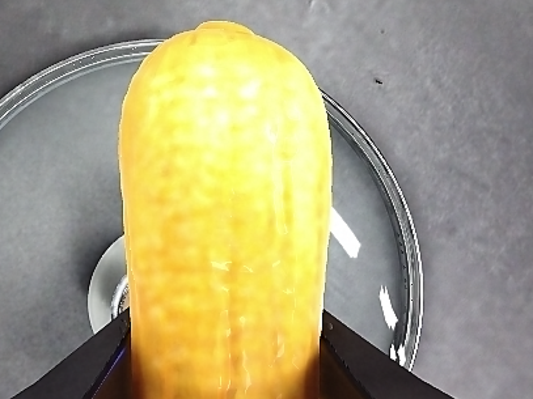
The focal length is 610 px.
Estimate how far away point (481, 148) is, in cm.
29.3
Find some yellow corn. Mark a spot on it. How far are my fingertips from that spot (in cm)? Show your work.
Where the fingertips would meet: at (221, 328), depth: about 13.4 cm
Yellow corn: at (207, 98), depth: about 10.2 cm
Forward = object depth - fingertip depth = 10.2 - 13.4 = -3.2 cm
Right of the fingertips: about -0.3 cm
Down from the fingertips: about -4.5 cm
Distance = sqrt(forward^2 + right^2 + down^2) = sqrt((-3.2)^2 + (-0.3)^2 + (-4.5)^2) = 5.5 cm
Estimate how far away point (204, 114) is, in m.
0.10
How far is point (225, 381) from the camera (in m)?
0.10
